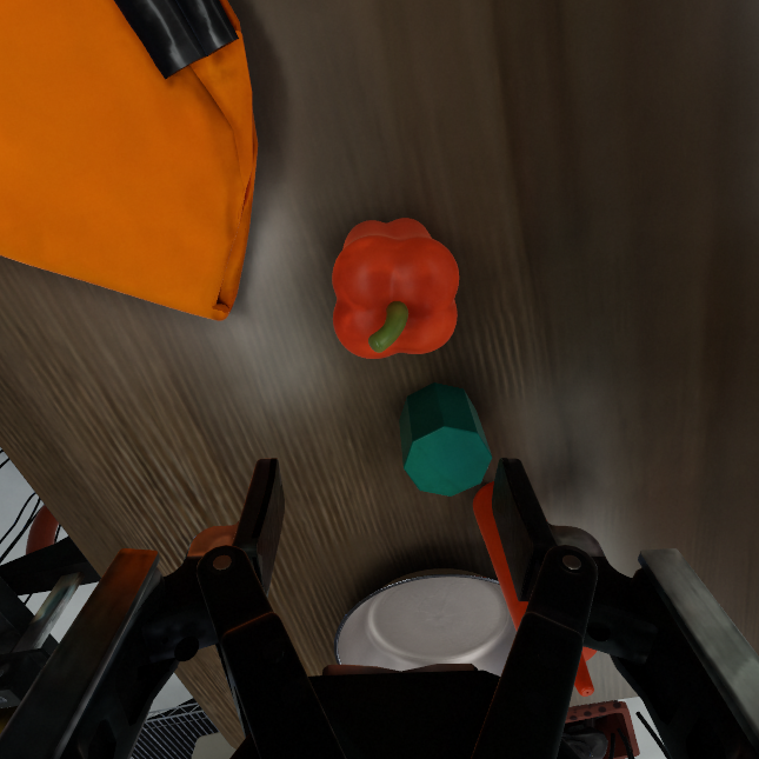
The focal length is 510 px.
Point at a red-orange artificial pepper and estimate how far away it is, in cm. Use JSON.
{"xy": [383, 320], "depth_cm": 17.9}
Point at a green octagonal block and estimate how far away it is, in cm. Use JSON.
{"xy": [457, 459], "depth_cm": 23.0}
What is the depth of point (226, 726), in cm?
41.2
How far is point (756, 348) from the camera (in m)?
0.247
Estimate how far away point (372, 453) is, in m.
0.278
